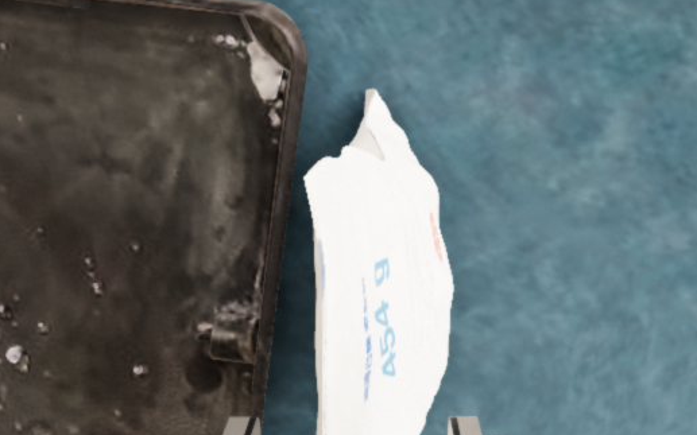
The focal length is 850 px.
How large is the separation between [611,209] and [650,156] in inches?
1.05

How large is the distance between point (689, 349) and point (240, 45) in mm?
233

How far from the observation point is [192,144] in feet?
1.125

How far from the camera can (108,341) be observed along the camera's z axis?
36.8 centimetres

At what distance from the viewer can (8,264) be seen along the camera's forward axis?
14.15 inches

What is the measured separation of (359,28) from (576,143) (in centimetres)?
10.0

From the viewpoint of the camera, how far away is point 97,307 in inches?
14.32

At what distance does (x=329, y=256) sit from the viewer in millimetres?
186

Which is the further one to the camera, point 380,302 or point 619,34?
point 619,34

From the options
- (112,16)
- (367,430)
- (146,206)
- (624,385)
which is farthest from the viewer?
(624,385)

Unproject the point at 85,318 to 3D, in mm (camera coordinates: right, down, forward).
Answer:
(-112, 43, 365)

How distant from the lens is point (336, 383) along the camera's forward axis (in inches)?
7.82

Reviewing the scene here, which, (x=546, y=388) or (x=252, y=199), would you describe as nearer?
(x=252, y=199)

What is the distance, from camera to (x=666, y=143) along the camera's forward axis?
34.5 cm

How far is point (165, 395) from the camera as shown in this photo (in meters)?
0.374

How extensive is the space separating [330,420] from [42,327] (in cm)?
21.7

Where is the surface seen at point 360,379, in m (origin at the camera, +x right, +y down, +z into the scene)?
(0.003, 0.044, 0.228)

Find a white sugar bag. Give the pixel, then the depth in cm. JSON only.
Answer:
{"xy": [363, 326], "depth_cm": 23.1}
